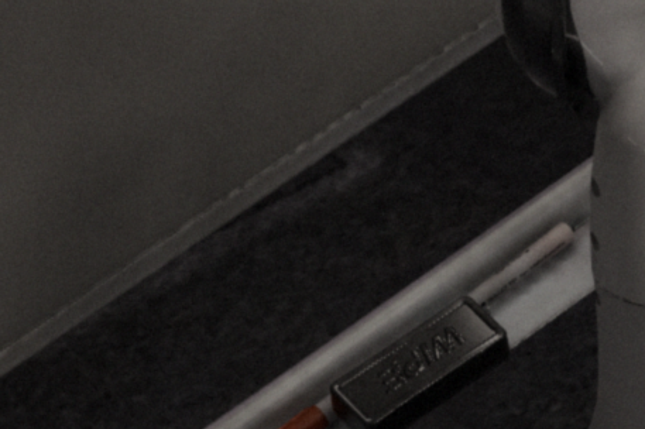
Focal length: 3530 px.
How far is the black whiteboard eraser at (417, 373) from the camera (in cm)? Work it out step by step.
Physical span: about 12.9 cm
Opposite edges: (344, 422), (495, 321)
Span in the image = sqrt((495 - 344)^2 + (422 - 321)^2) = 182 px
Distance from the camera = focal length * physical span / span in the image = 3530 * 12.9 / 182 = 250.2 cm
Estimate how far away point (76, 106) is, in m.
2.239
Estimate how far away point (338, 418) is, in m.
2.519
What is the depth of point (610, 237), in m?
1.789
